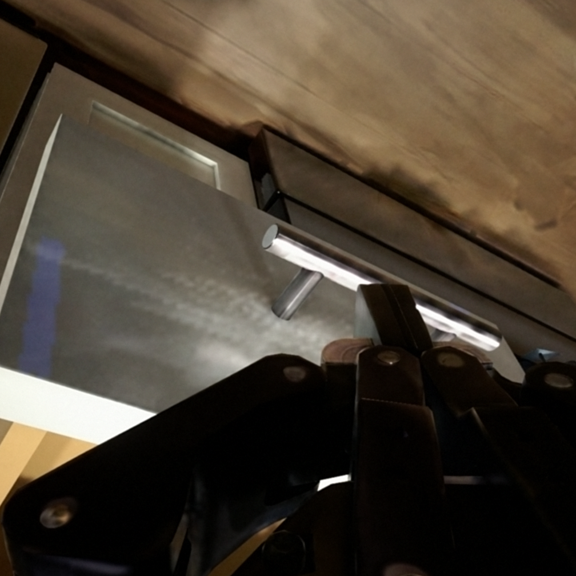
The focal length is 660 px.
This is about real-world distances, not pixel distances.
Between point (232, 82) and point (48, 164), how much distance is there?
31.74 inches

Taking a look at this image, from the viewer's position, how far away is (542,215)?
1.26m

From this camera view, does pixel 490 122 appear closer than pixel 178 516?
No

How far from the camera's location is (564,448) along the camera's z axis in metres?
0.10

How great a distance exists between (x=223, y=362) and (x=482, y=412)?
0.14 meters

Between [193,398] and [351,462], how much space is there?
28 mm

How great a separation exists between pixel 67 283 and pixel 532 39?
3.387 ft

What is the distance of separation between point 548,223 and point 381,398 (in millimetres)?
1276

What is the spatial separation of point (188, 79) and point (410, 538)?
1011mm

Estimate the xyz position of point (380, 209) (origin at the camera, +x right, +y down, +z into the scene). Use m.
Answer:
(0.152, -0.128, 1.073)

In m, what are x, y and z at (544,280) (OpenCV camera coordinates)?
(0.534, -0.015, 1.370)

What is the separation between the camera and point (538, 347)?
1.00 m

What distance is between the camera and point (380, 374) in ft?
0.39

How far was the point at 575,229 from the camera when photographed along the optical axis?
4.259 ft

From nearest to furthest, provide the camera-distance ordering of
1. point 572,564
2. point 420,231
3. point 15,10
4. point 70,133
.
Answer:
point 572,564
point 70,133
point 15,10
point 420,231

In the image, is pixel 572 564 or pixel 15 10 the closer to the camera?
pixel 572 564

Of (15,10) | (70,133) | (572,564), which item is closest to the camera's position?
(572,564)

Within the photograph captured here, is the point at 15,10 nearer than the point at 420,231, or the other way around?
the point at 15,10

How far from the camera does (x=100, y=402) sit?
189 mm

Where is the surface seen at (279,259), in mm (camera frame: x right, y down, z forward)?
(-4, -14, 318)

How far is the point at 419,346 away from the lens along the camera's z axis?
13.6cm

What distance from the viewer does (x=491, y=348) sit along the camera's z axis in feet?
1.01

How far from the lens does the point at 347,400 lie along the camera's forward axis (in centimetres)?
12.1
